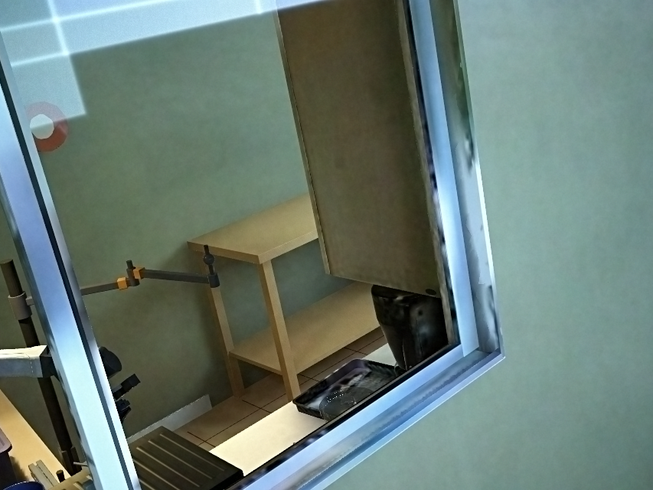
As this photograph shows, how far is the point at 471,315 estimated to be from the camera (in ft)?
5.090

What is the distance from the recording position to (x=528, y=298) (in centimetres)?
159.2

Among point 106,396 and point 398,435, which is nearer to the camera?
point 106,396

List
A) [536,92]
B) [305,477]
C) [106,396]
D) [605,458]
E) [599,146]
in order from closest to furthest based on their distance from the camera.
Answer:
[106,396], [305,477], [536,92], [599,146], [605,458]

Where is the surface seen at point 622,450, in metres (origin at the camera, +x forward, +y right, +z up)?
(1.931, 0.721, -0.500)

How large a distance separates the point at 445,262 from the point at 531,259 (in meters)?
0.206

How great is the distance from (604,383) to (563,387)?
0.569ft

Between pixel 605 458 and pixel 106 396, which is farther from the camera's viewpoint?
pixel 605 458

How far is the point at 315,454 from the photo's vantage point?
1313mm

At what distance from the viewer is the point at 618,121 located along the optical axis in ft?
5.724

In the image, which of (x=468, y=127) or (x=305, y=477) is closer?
(x=305, y=477)

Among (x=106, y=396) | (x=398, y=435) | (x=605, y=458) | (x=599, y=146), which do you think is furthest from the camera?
(x=605, y=458)

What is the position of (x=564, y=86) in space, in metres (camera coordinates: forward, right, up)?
(1.592, 0.478, 0.318)

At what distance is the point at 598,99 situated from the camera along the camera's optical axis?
1681mm

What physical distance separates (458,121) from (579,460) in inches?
34.39

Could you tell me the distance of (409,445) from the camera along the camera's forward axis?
139.8cm

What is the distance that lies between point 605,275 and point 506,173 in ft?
1.484

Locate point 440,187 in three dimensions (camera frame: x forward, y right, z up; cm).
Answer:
(144.8, 20.9, 10.6)

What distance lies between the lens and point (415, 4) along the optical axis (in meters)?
1.352

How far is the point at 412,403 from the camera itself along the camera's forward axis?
56.79 inches

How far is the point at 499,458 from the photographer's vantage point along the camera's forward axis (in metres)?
1.586

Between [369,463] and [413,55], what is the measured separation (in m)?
0.703

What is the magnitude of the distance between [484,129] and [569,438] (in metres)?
0.756
